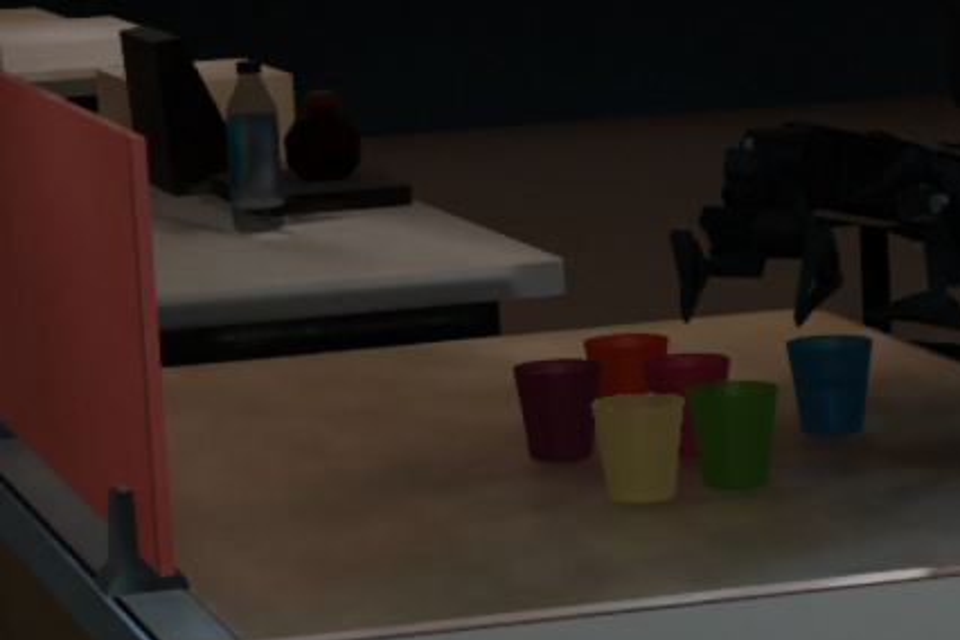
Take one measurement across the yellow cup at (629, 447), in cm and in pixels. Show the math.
Physical span ~ 6.6 cm
Edge pixels: (599, 447), (678, 447)
Span in the image = 678 - 599 = 79 px
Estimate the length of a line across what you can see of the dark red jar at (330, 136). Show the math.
Physical span ~ 10.4 cm
Edge pixels: (283, 136), (362, 136)
Span in the image = 362 - 283 = 79 px
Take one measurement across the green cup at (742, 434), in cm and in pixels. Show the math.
Physical span ~ 6.7 cm
Edge pixels: (694, 434), (772, 434)
Span in the image = 772 - 694 = 78 px
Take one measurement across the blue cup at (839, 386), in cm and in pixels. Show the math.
Physical span ~ 6.7 cm
Edge pixels: (793, 386), (867, 386)
Span in the image = 867 - 793 = 74 px
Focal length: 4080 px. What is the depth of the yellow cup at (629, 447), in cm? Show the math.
Depth = focal length * physical span / span in the image = 4080 * 6.6 / 79 = 340.9 cm
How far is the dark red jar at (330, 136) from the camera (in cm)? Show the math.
Depth = focal length * physical span / span in the image = 4080 * 10.4 / 79 = 537.1 cm
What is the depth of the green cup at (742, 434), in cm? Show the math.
Depth = focal length * physical span / span in the image = 4080 * 6.7 / 78 = 350.5 cm
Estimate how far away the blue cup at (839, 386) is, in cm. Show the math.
Depth = focal length * physical span / span in the image = 4080 * 6.7 / 74 = 369.4 cm
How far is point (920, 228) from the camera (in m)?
3.772
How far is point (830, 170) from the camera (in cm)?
371.4
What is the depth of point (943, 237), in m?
3.353
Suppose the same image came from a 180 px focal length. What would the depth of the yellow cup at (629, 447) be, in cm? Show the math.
Depth = focal length * physical span / span in the image = 180 * 6.6 / 79 = 15.0 cm
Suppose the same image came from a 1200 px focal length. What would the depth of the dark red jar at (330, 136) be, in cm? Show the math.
Depth = focal length * physical span / span in the image = 1200 * 10.4 / 79 = 158.0 cm
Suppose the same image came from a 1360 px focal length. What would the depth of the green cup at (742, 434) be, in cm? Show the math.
Depth = focal length * physical span / span in the image = 1360 * 6.7 / 78 = 116.8 cm
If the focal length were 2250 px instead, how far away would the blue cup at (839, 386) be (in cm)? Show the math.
Depth = focal length * physical span / span in the image = 2250 * 6.7 / 74 = 203.7 cm
